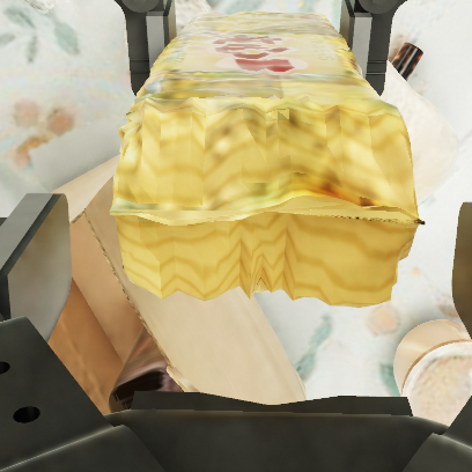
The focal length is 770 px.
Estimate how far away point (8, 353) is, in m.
0.082
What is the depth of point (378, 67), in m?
0.243
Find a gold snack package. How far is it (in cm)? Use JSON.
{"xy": [268, 184], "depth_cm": 14.3}
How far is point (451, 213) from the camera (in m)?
0.529
